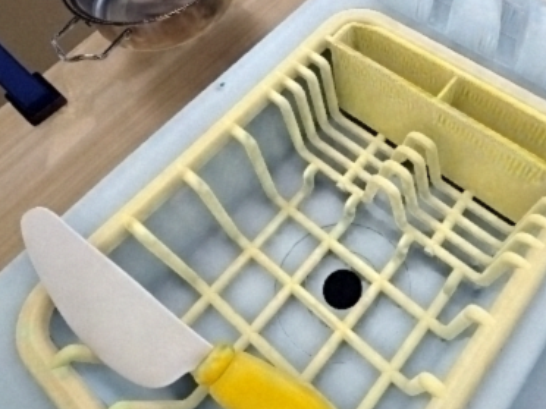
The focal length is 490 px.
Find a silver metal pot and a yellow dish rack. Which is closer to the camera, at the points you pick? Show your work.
Silver metal pot: pixel (156, 3), depth ≈ 30.7 cm
Yellow dish rack: pixel (493, 119), depth ≈ 20.2 cm
Compare the depths: 20.2 < 30.7
Answer: yellow dish rack
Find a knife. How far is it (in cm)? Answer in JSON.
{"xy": [55, 247], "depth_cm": 16.3}
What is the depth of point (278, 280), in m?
0.22
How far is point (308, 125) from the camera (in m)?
0.22
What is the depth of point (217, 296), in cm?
21.4
